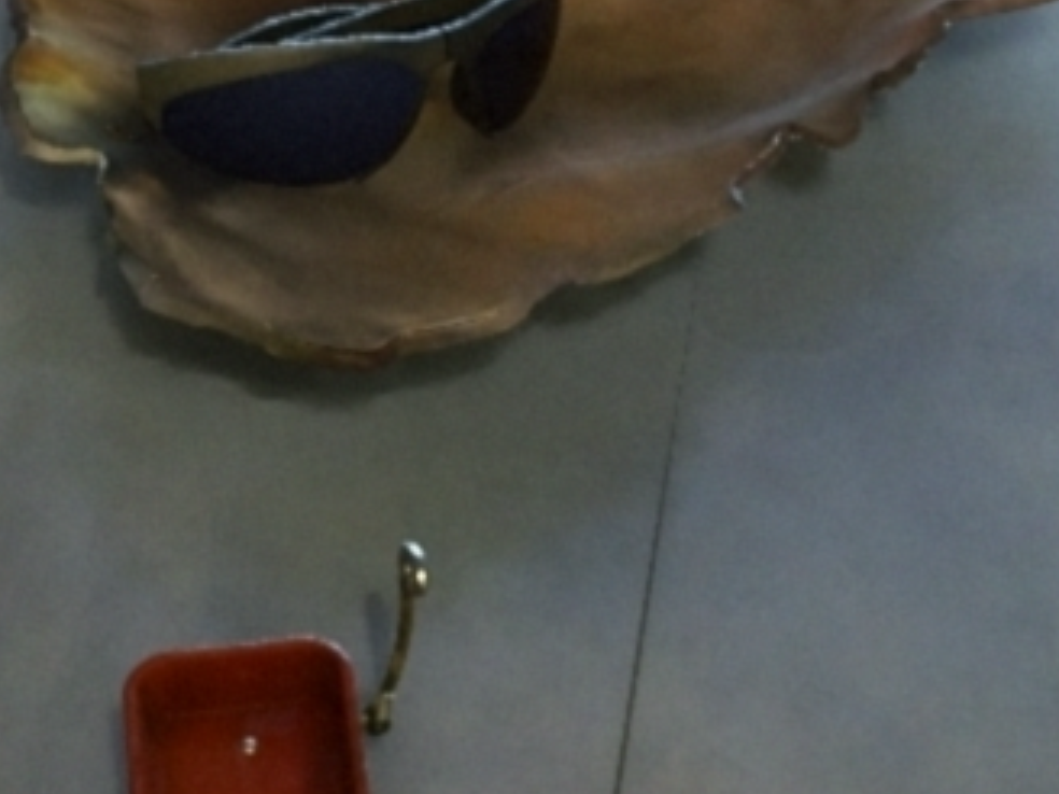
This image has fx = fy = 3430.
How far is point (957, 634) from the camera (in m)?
0.78
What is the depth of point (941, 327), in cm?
85.4
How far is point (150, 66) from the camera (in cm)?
87.1
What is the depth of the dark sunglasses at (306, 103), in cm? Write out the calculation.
Actual size: about 11.1 cm
Endpoints: (168, 141), (558, 35)
Apparent size = sqrt((558 - 168)^2 + (141 - 35)^2) = 404 px
Distance from the camera = focal length * actual size / apparent size = 3430 * 11.1 / 404 = 94.2 cm
